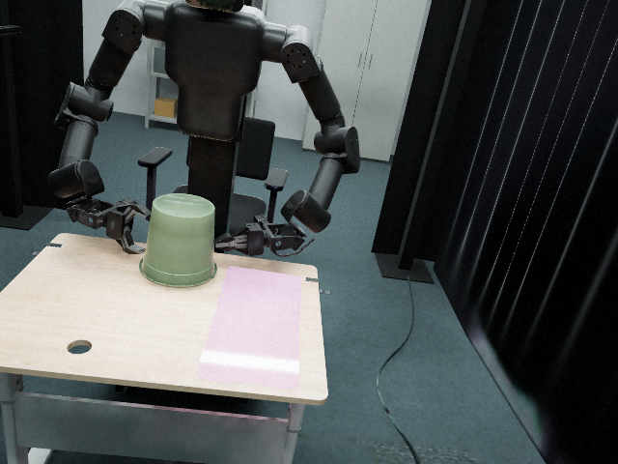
viewer distance to the green plastic bin near 181,264 (m): 1.35
point 113,320 z distance from camera (m): 1.20
point 143,432 vs point 411,379 closest: point 143,432
true distance the pink rectangular sheet near 248,306 to the green plastic bin near 181,264 (m): 0.21
